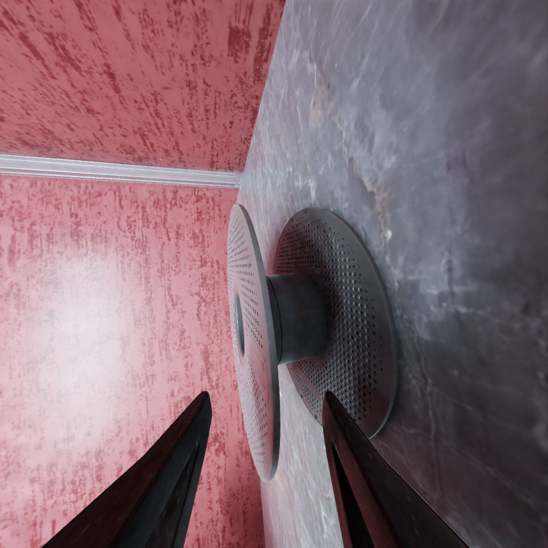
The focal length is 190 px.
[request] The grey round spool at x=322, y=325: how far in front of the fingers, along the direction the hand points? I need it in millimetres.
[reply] Roughly 60 mm ahead of the tips.
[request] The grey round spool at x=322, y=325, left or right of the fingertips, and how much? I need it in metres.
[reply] About 0.041 m right.
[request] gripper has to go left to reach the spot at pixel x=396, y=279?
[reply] No.
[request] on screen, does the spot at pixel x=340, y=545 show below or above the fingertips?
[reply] The spot at pixel x=340, y=545 appears below the fingertips in the camera image.
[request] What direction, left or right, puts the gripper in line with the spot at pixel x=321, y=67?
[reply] It's right for the spot at pixel x=321, y=67.
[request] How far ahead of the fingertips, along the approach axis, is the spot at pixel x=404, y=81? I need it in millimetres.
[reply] Close to 38 mm.
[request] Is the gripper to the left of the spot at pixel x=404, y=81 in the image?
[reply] Yes.
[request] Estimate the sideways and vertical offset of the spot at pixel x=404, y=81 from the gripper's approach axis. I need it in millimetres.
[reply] In gripper coordinates, pointing the fingers straight at the spot at pixel x=404, y=81 calls for a shift of 61 mm right and 143 mm up.
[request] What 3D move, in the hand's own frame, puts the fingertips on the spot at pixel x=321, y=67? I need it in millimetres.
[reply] Move the gripper 38 mm right, 189 mm up and 112 mm forward.
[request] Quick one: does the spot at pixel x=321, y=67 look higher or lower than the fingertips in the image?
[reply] The spot at pixel x=321, y=67 is higher in the image.
